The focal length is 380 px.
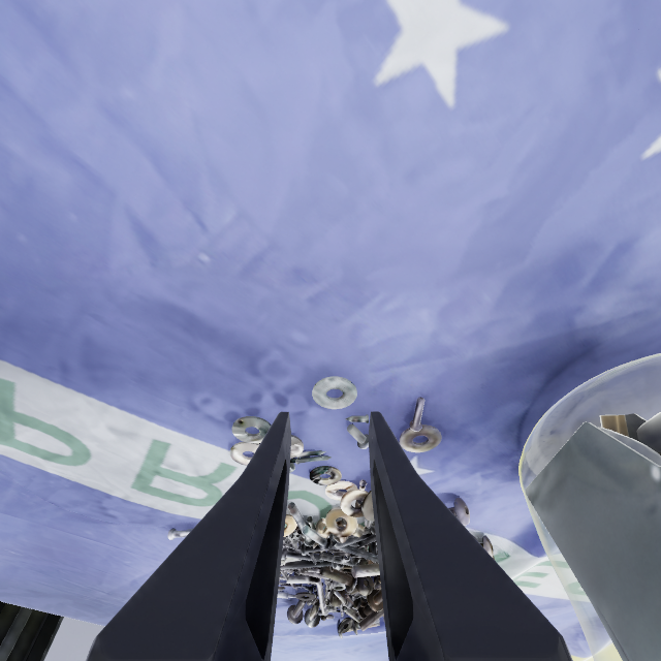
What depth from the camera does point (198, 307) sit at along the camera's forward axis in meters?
0.120

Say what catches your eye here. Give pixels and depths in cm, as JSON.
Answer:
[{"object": "pale washer", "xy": [320, 398], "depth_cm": 14.2}]

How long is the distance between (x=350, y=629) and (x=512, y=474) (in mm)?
212

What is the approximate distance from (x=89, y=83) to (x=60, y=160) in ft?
0.068

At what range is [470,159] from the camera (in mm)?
94

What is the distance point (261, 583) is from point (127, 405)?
0.278 feet

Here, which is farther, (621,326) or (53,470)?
(53,470)

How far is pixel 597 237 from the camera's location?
4.17 inches

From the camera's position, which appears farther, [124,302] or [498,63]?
[124,302]

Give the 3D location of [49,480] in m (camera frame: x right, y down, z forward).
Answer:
(-0.134, 0.071, 0.180)

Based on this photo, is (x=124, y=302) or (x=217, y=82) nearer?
(x=217, y=82)

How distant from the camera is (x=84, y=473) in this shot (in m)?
0.176

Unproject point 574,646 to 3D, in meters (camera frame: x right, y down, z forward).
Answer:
(0.221, 0.286, 0.343)

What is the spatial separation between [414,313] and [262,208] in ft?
0.186

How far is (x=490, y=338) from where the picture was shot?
0.420 ft

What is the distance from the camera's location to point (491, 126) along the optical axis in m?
0.089

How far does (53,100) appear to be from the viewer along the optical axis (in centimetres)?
8.6

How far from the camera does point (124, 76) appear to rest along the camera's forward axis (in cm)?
8.3
